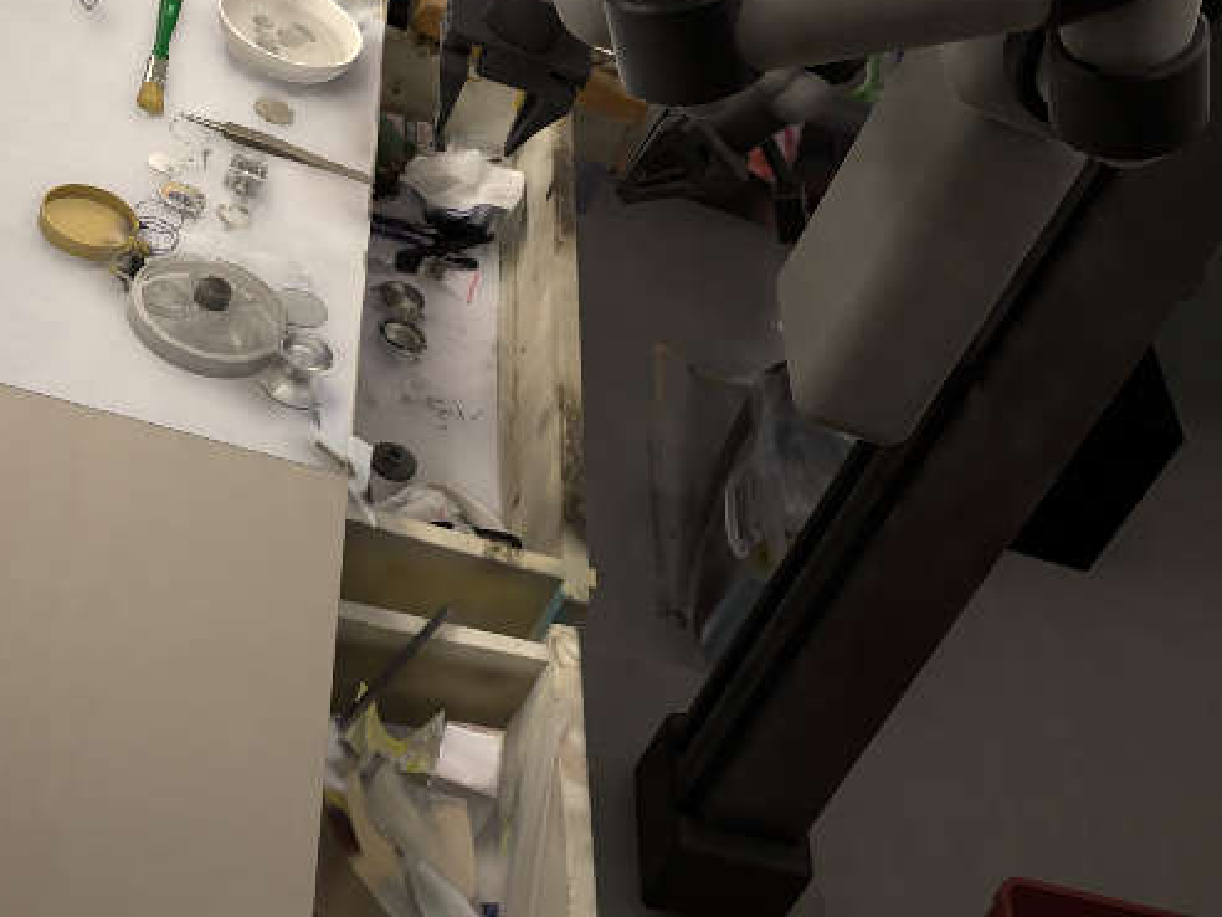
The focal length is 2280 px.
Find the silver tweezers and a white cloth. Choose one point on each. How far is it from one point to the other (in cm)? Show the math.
Silver tweezers: pixel (239, 132), depth ≈ 153.1 cm
White cloth: pixel (488, 202), depth ≈ 186.4 cm
Gap across the image ≈ 11.7 cm
Depth gap = 186.4 - 153.1 = 33.3 cm
Total distance = √(gap across the image² + depth gap²) = √(11.7² + 33.3²) = 35.3 cm
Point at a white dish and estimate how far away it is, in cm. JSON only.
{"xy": [311, 41], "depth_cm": 165.0}
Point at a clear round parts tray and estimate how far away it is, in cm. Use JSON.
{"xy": [167, 309], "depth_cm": 135.8}
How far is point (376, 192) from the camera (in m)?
1.843
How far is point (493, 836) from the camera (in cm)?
141.3
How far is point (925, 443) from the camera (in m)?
1.673
